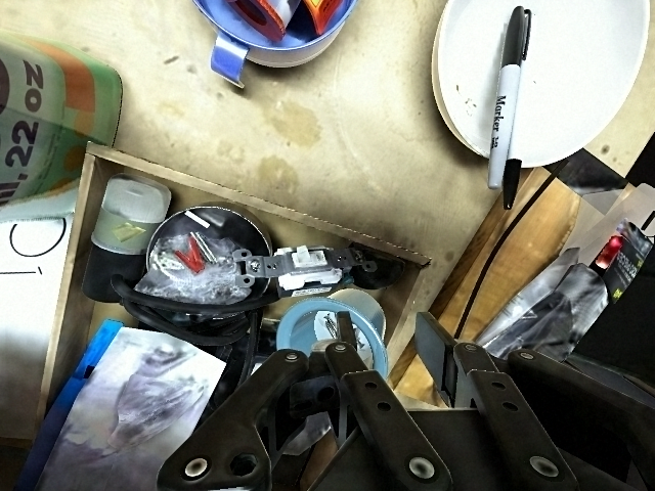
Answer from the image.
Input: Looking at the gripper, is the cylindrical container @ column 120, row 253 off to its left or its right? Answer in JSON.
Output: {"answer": "left"}
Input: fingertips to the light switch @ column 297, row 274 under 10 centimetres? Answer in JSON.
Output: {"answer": true}
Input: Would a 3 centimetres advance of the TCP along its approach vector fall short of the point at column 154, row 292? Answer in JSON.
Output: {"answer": true}
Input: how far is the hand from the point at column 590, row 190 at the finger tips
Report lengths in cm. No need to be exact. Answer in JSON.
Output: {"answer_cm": 23}
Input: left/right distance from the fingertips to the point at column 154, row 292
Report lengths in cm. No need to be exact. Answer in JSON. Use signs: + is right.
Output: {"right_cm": -15}
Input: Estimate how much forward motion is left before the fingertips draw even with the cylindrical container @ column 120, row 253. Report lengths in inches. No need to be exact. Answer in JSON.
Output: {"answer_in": 2}
